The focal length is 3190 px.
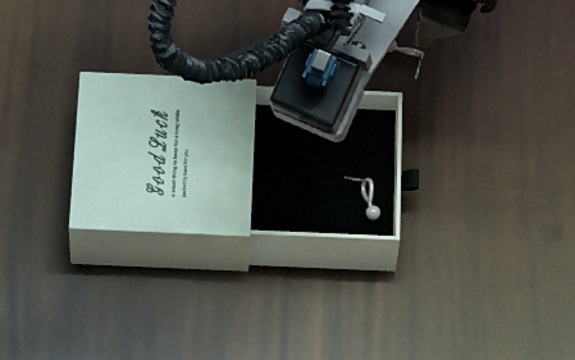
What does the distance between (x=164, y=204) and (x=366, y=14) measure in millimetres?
154

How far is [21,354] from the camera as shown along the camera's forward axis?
1377 millimetres

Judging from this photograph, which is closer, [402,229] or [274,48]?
[274,48]

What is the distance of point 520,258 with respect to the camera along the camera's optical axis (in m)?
1.406

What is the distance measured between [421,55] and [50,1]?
172mm

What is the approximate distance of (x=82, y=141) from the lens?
4.550 ft

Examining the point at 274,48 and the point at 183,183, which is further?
the point at 183,183

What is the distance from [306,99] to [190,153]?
0.104 m

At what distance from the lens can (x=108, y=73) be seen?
1403 millimetres

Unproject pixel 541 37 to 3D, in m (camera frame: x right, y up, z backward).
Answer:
(0.116, 0.065, -1.459)

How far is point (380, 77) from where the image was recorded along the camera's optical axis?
4.747 ft

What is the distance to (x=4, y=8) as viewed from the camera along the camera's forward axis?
1.457m

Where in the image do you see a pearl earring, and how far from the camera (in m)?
(374,212), 1.384 m

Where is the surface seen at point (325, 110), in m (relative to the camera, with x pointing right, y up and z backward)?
(0.016, 0.028, -1.296)

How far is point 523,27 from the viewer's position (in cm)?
146.1

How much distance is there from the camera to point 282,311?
1.390 meters

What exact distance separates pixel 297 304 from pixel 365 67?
0.133 m
